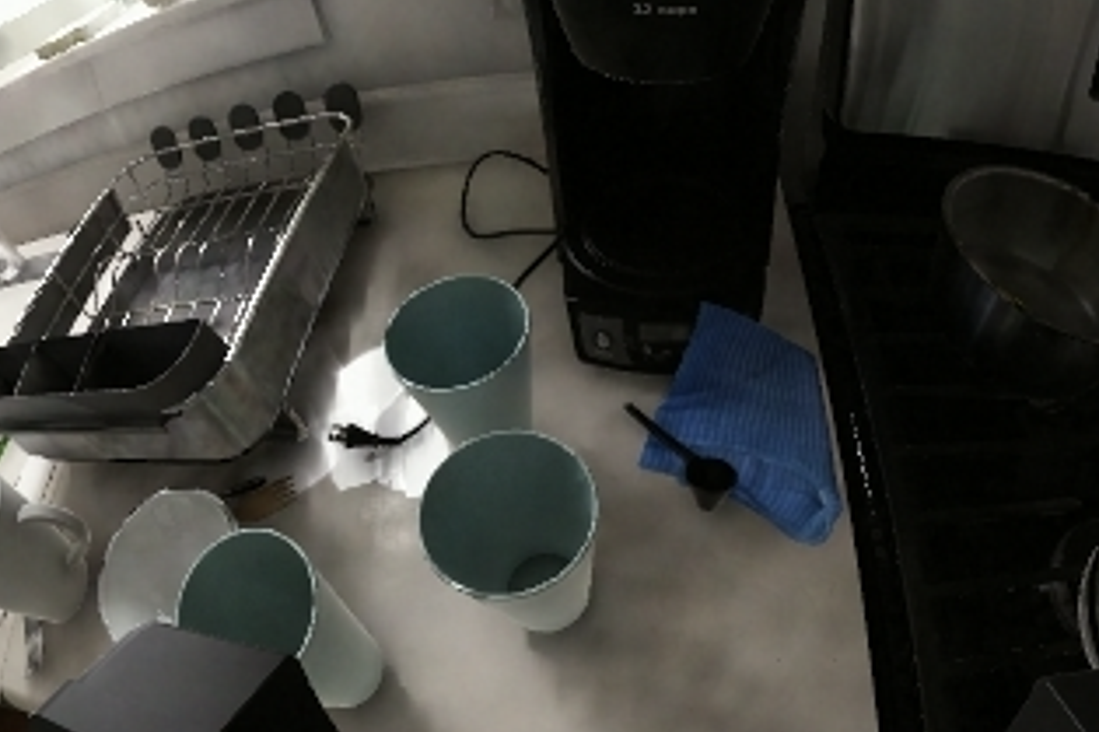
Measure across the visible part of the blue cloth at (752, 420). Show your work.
Real size ≈ 13.4 cm
Edges: (672, 380), (832, 460)
Apparent size = √((832 - 672)² + (460 - 380)²) = 179 px
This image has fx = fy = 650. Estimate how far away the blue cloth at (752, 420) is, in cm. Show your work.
Depth = focal length × real size / apparent size = 650 × 13.4 / 179 = 48.7 cm
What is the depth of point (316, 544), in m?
0.431
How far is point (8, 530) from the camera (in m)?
0.310
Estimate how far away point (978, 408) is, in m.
0.520
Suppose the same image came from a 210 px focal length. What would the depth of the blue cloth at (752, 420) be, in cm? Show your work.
Depth = focal length × real size / apparent size = 210 × 13.4 / 179 = 15.7 cm
